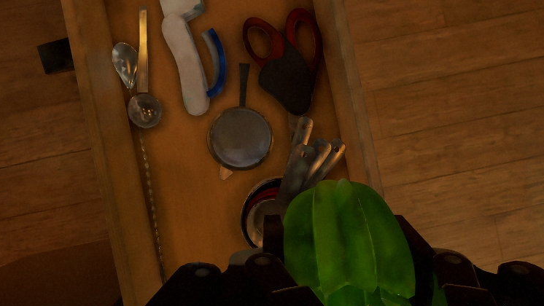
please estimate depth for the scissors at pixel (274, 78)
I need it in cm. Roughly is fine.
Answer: About 44 cm
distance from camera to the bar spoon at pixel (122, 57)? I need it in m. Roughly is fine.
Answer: About 0.45 m
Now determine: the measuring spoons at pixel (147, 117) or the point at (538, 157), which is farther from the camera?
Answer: The point at (538, 157)
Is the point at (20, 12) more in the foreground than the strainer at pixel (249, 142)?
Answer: No
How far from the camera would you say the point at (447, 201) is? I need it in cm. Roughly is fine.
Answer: About 108 cm
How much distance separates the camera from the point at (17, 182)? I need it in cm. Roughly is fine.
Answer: About 104 cm
